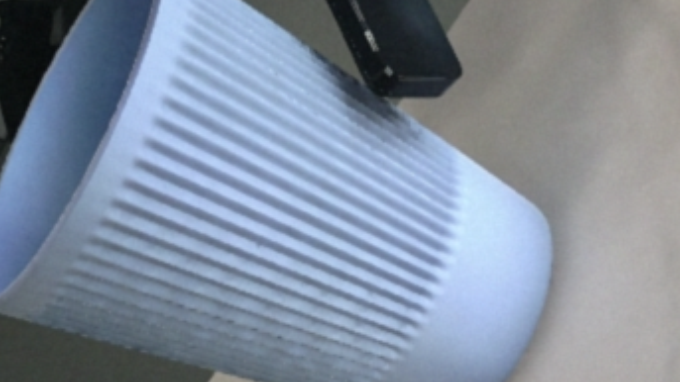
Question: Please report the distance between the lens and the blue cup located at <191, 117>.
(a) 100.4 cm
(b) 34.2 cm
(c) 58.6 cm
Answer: b

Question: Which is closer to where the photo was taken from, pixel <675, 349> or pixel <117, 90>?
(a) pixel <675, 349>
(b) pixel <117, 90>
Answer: a

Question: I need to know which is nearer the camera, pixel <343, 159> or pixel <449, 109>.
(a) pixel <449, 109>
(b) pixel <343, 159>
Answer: b

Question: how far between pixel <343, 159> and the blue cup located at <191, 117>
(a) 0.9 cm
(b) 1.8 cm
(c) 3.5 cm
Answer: c

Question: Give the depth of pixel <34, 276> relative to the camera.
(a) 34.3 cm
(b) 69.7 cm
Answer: a

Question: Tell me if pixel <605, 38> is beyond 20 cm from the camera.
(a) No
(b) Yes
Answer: b

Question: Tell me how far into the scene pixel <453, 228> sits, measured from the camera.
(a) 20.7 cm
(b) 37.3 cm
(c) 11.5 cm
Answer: b

